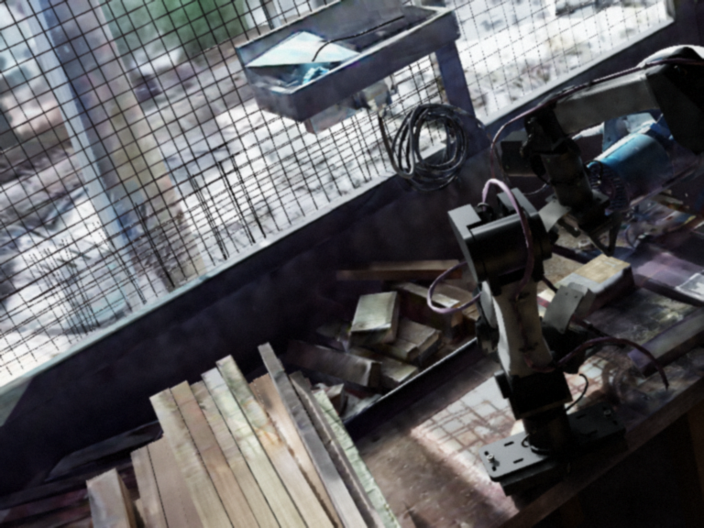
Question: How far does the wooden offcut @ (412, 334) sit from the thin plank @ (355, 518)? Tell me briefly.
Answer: Somewhere around 0.55 metres.

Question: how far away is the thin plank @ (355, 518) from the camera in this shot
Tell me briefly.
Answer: Approximately 1.11 metres.

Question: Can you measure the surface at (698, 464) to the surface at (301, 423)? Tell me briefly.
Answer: Best guess: 0.72 metres.

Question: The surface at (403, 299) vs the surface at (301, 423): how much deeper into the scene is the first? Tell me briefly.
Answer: The surface at (403, 299) is 0.45 metres farther back.

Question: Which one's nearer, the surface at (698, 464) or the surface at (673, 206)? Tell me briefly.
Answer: The surface at (698, 464) is nearer the lens.

